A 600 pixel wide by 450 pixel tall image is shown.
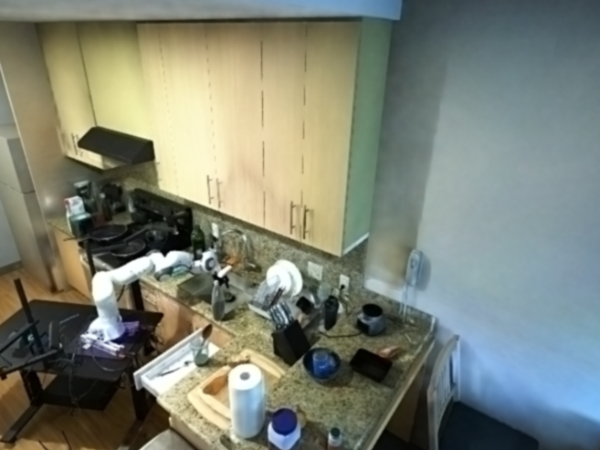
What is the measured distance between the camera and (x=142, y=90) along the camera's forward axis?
2.60 metres

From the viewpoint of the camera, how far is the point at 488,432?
6.628ft

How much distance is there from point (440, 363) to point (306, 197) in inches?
42.41

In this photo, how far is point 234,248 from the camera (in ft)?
10.04

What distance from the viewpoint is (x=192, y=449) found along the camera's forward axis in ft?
6.15

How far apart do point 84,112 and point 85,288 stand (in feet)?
5.65

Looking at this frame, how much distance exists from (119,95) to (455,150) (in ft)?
7.79

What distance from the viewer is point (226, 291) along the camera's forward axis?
117.10 inches

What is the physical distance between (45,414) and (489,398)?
298.1 cm

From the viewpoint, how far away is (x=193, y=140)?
244.5 centimetres

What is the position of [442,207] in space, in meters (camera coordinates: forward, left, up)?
(1.919, -0.724, 0.089)

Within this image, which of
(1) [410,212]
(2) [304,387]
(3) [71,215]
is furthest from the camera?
(3) [71,215]

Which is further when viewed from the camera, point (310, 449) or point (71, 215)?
point (71, 215)

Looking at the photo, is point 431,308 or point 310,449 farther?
point 431,308

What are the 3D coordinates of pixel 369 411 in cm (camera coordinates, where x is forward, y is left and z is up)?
(171.6, -31.3, -83.8)

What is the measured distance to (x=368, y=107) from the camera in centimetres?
180.4

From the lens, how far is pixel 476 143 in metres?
1.72

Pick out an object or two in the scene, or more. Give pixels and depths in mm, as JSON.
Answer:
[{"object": "wooden cutting board", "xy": [223, 422], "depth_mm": 1766}, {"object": "black box", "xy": [363, 361], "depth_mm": 1976}, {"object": "large white plate", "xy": [294, 284], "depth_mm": 2563}, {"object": "white paper towel roll", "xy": [251, 408], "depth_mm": 1521}, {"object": "frying pan", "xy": [116, 231], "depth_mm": 3408}]
